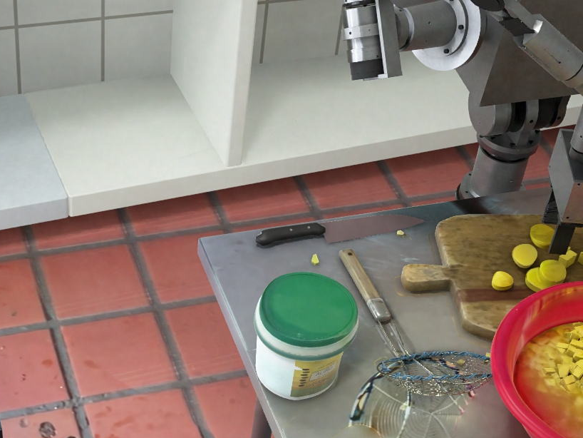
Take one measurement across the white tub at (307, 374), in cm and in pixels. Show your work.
Real span: about 12.8 cm
Edges: (256, 345), (340, 360)
Span in pixels = sqrt((340 - 256)^2 + (360 - 345)^2) = 85 px
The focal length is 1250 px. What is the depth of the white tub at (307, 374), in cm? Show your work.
Depth = focal length * real span / span in pixels = 1250 * 12.8 / 85 = 188.2 cm
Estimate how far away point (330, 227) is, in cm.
219.5
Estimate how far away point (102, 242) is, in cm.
345.4
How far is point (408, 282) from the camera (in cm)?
208.7
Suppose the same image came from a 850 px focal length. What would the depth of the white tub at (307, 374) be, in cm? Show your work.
Depth = focal length * real span / span in pixels = 850 * 12.8 / 85 = 128.0 cm
